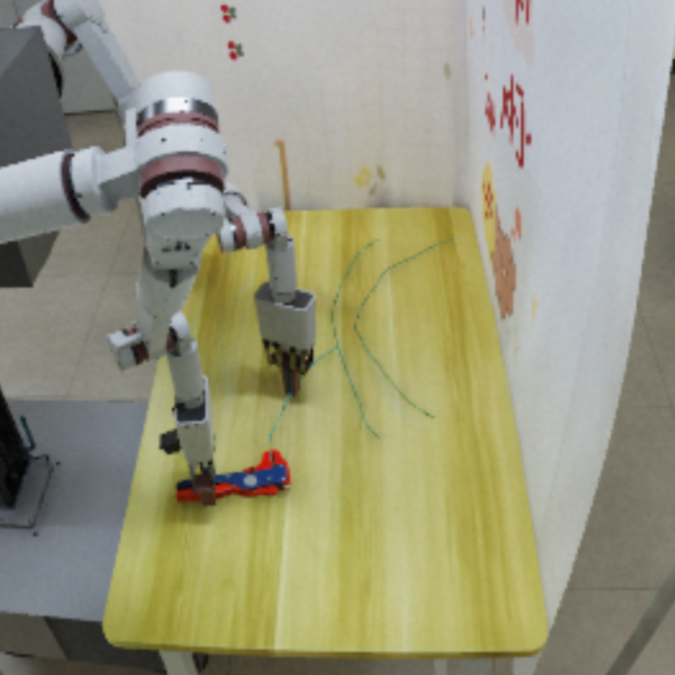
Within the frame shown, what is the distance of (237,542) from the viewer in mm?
1145

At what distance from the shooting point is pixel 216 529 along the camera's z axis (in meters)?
1.16

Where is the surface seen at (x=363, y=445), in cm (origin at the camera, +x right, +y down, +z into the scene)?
(4.1, 16.5, 127.8)

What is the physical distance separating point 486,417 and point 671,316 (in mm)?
1572

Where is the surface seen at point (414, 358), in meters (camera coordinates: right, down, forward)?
(0.132, 0.034, 1.419)

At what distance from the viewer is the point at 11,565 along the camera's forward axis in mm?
1487

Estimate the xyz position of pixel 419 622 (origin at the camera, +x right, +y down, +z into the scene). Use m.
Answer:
(0.118, 0.370, 1.053)

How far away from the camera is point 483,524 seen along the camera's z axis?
1.17 metres

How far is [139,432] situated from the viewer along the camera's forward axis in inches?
68.83

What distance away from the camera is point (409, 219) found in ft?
5.65

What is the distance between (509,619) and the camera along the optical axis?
1053 millimetres

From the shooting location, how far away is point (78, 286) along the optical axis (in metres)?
2.77

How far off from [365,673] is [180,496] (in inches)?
32.26

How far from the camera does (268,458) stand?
1233 mm

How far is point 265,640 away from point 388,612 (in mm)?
168
